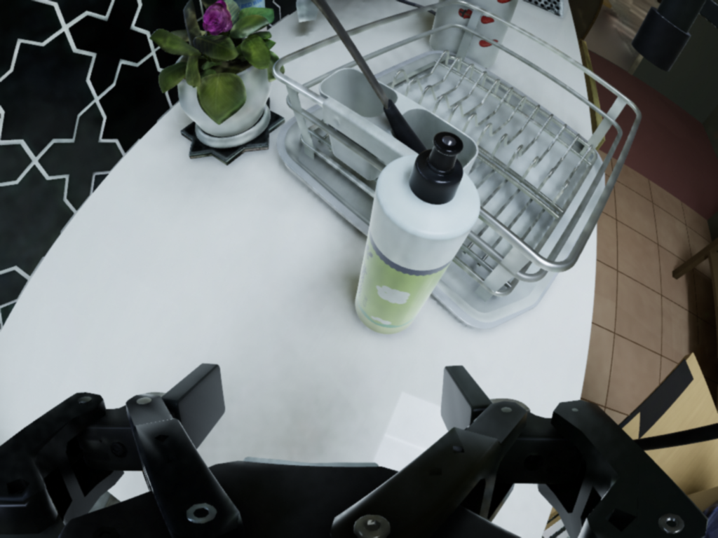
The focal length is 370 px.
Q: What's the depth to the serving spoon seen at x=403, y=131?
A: 275 millimeters
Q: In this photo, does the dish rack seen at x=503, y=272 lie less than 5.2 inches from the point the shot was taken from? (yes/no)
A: No
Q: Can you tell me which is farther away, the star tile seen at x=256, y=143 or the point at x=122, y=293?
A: The star tile seen at x=256, y=143
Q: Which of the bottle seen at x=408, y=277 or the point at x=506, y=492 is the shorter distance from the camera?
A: The point at x=506, y=492
